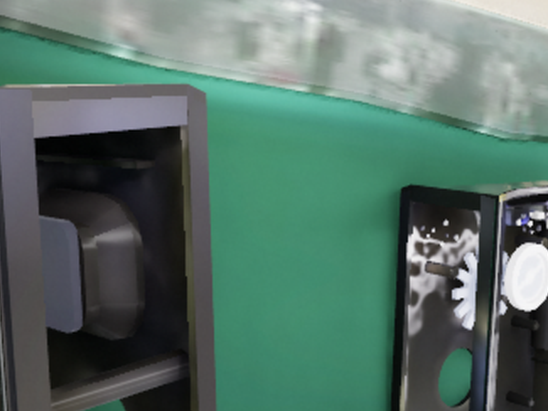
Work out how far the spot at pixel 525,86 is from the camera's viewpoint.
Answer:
Approximately 0.443 metres.
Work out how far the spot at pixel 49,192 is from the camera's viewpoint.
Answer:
Approximately 0.239 metres.
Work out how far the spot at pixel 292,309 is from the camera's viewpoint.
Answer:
Approximately 0.371 metres.
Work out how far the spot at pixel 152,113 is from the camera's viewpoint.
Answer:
Approximately 0.186 metres.
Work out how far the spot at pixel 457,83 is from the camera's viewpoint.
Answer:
Approximately 0.411 metres.
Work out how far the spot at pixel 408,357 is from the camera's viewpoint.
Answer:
Approximately 0.414 metres.
